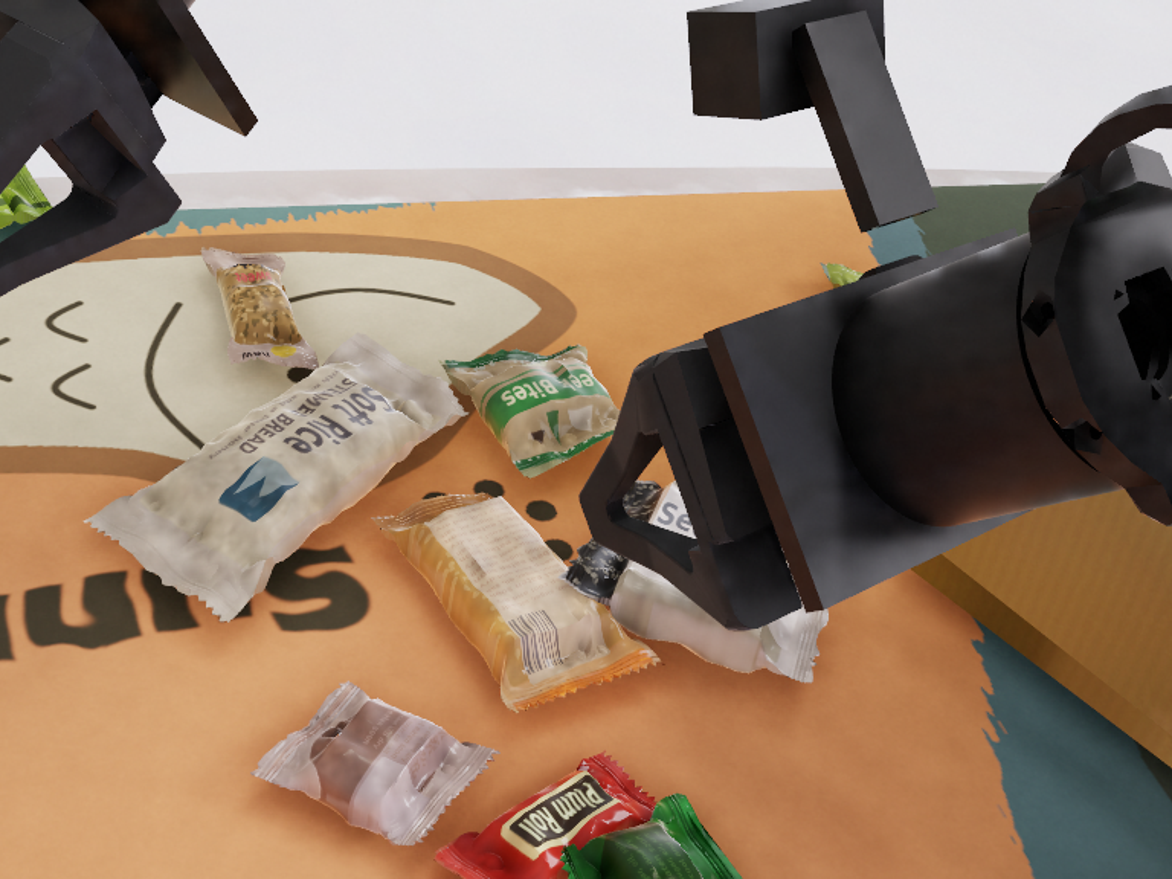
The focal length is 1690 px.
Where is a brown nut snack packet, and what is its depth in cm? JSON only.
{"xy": [241, 292], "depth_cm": 61.6}
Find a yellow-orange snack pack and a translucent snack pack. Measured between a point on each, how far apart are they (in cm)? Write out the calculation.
Yellow-orange snack pack: at (508, 615), depth ~ 49.4 cm
Translucent snack pack: at (353, 742), depth ~ 45.4 cm
Gap in the image plane ~ 5.3 cm
Depth gap = 49.4 - 45.4 = 4.0 cm
Total distance = sqrt(gap in the image plane**2 + depth gap**2) = sqrt(5.3**2 + 4.0**2) = 6.6 cm
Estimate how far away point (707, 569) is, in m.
0.392
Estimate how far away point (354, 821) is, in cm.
44.9
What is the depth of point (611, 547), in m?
0.451
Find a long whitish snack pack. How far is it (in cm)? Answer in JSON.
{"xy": [206, 505], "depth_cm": 51.9}
